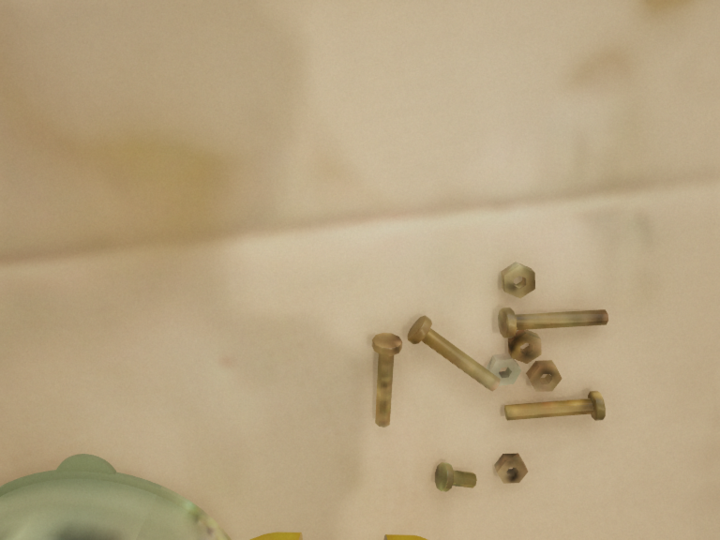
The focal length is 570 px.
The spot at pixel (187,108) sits five inches from the camera.
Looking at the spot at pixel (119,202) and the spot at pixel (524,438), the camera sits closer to the spot at pixel (119,202).
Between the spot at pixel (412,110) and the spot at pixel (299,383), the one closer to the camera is the spot at pixel (412,110).
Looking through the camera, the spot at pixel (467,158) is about five inches away.
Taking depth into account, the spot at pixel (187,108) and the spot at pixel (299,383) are three inches apart.
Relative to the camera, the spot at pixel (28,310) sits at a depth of five inches.
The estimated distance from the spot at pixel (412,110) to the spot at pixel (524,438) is three inches.
